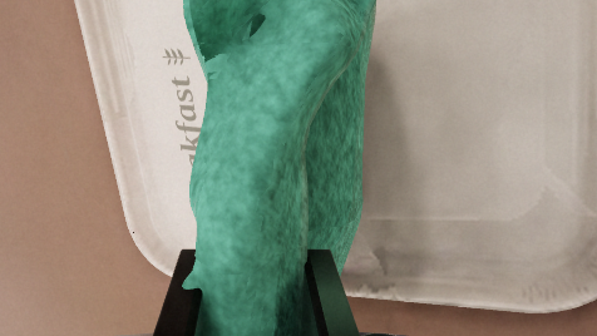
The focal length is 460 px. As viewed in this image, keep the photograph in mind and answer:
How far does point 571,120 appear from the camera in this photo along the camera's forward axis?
0.164 meters

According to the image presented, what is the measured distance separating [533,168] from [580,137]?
0.054 feet

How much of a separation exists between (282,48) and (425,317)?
0.503 feet

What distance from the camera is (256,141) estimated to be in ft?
0.290

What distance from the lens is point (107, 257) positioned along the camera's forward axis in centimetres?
27.5

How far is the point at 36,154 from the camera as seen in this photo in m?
0.278

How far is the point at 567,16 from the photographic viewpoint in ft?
0.518

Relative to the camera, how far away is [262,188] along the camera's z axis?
86 mm

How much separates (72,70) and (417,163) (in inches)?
7.51

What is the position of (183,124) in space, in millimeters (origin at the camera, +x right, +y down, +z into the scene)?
(-57, -21, 224)

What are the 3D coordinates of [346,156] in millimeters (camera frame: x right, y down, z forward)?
(12, -3, 126)

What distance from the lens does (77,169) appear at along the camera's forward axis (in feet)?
0.874

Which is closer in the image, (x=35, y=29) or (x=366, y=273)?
(x=366, y=273)

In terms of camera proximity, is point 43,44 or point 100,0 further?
point 43,44

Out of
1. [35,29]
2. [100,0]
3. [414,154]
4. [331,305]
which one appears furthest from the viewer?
[35,29]

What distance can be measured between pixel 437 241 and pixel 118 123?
0.535ft

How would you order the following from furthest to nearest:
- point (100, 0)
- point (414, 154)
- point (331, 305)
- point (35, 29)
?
point (35, 29) > point (100, 0) > point (414, 154) > point (331, 305)

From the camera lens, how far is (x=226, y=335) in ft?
0.275

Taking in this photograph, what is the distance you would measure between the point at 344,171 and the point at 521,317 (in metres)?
0.114

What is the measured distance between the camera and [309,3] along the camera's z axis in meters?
0.093

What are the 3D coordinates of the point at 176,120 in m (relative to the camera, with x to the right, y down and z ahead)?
(-0.061, -0.023, 0.225)

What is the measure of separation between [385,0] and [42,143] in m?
0.219

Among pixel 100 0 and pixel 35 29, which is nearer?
pixel 100 0
